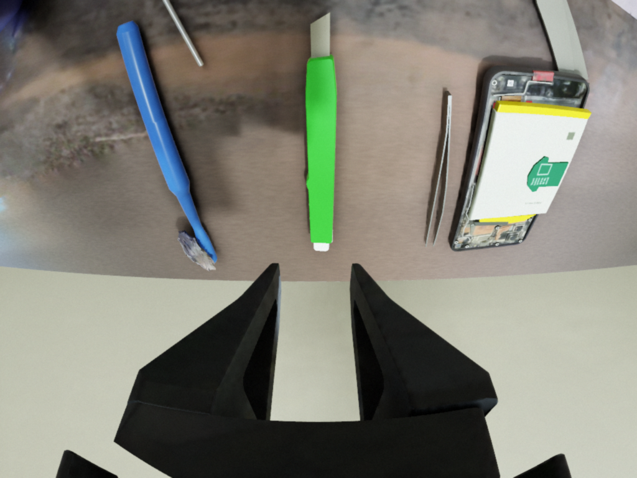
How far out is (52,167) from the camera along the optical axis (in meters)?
0.178

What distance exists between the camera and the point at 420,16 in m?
0.117

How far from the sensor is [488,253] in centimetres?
26.3

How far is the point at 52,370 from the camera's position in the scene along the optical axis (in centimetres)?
23.6

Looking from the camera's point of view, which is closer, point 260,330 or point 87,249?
point 260,330

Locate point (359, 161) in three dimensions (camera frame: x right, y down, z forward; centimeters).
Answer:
(2.5, -4.8, 18.8)

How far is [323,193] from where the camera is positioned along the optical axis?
0.197 metres

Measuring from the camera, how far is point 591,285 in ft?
0.977

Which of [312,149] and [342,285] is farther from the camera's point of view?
[342,285]

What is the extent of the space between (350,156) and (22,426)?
1.431ft

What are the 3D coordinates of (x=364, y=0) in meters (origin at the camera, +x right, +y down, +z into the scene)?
(0.021, -0.110, 0.113)

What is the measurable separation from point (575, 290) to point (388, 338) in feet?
1.265

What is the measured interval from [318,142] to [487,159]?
3.98 inches

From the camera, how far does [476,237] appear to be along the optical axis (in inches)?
9.09

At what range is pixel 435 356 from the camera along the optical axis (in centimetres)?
6.1

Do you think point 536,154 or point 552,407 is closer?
point 536,154

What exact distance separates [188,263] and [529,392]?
14.00 inches
